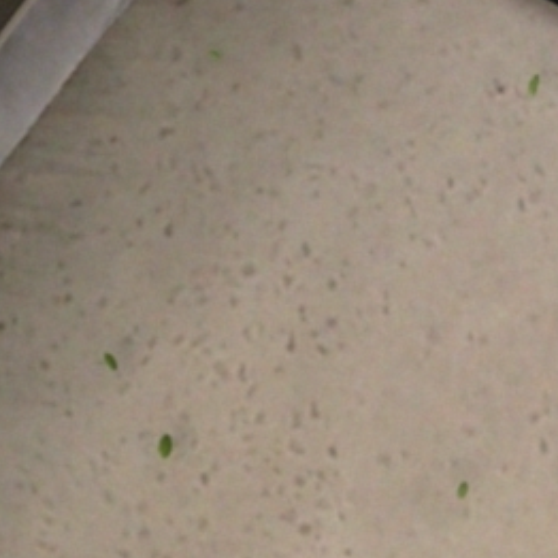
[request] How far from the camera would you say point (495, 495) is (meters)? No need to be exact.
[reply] about 0.38m
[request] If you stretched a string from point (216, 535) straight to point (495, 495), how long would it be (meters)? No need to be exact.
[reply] about 0.08m
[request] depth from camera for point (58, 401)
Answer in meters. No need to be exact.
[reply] about 0.38m
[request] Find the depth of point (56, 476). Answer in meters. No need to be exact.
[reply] about 0.38m
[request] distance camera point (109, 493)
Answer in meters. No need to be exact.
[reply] about 0.38m
